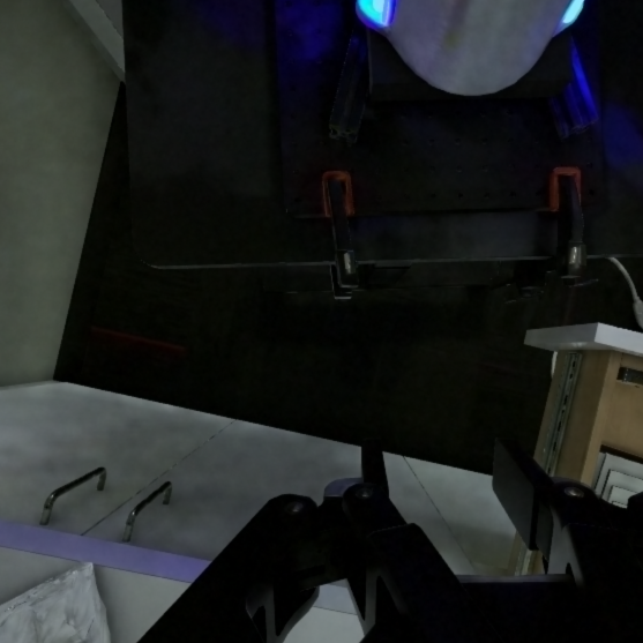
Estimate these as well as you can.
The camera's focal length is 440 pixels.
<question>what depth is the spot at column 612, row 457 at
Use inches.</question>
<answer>18.7 inches</answer>
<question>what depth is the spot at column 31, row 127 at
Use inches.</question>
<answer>35.5 inches</answer>
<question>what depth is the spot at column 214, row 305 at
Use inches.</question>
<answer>48.3 inches</answer>
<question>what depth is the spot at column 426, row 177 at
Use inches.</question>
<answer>16.5 inches</answer>
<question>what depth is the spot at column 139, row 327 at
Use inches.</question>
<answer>48.4 inches</answer>
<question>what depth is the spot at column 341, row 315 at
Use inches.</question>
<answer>47.9 inches</answer>
